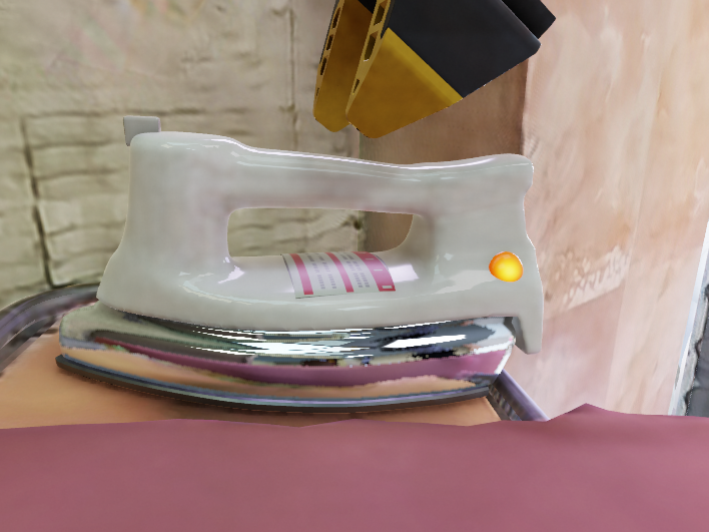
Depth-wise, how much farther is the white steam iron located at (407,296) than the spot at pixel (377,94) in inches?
Around 2.3 inches.

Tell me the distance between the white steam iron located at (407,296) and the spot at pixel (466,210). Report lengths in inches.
Around 2.1 inches.

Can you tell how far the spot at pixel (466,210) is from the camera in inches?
Around 10.7 inches.

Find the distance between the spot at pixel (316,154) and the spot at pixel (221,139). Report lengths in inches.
Around 1.8 inches.

